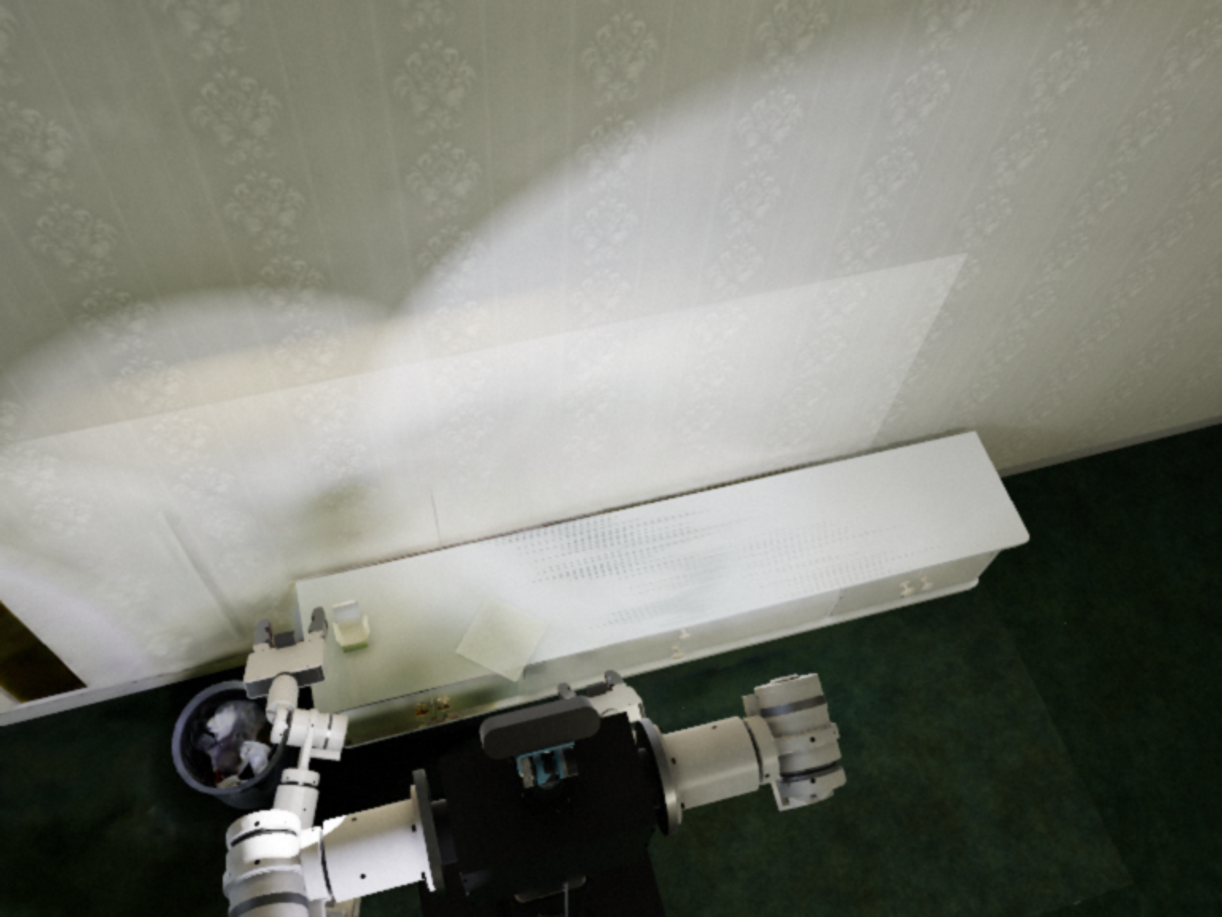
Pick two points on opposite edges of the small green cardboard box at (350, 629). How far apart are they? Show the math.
Real size ≈ 11.2 cm
Endpoints: (344, 602), (356, 649)
Size in pixels = √((356 - 344)² + (649 - 602)²) = 49 px
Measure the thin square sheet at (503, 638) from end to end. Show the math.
Real size ≈ 16.0 cm
Endpoints: (472, 623), (532, 653)
Size in pixels = √((532 - 472)² + (653 - 623)²) = 67 px
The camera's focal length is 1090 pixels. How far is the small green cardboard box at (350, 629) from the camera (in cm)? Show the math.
Distance = focal length · real size / size in pixels = 1090 · 11.2 / 49 = 249.1 cm
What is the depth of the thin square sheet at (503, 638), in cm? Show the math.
Distance = focal length · real size / size in pixels = 1090 · 16.0 / 67 = 260.3 cm
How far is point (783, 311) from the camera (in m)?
2.236
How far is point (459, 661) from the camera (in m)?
2.518
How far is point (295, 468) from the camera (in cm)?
220.7
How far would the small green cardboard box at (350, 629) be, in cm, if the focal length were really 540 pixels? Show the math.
Distance = focal length · real size / size in pixels = 540 · 11.2 / 49 = 123.4 cm
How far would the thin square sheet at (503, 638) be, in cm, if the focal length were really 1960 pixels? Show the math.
Distance = focal length · real size / size in pixels = 1960 · 16.0 / 67 = 468.1 cm
